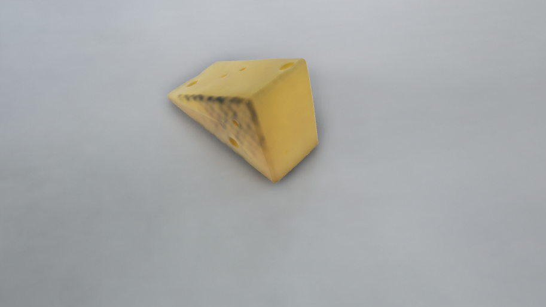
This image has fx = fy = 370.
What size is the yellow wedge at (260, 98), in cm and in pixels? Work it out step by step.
True span ≈ 6.8 cm
Edge pixels: (215, 62), (317, 143)
Span in the image = √((317 - 215)² + (143 - 62)²) = 130 px
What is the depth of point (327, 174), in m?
0.18
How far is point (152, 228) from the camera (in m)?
0.15
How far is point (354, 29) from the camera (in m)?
0.23
